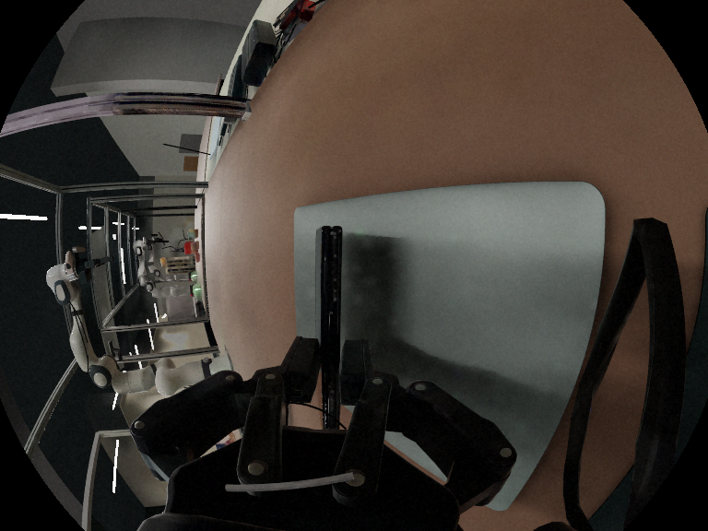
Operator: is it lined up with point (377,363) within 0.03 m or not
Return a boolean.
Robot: false
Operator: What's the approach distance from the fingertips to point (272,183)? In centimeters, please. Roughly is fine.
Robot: 28 cm
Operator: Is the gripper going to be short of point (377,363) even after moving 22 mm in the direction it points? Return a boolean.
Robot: true
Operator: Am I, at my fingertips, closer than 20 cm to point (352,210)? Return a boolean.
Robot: true
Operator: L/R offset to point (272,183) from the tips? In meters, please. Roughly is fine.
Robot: left 0.13 m
